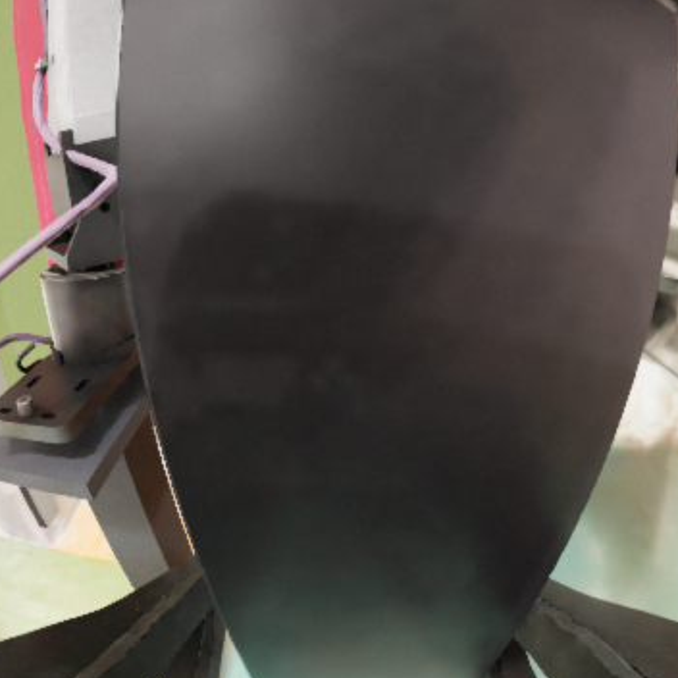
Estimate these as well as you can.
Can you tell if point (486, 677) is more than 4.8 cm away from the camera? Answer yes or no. yes
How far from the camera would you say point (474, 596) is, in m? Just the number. 0.046
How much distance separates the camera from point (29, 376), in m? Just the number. 0.220
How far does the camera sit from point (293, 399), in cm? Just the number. 3.1
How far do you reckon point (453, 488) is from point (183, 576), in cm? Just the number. 5.9
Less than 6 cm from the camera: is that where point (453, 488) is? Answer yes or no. yes
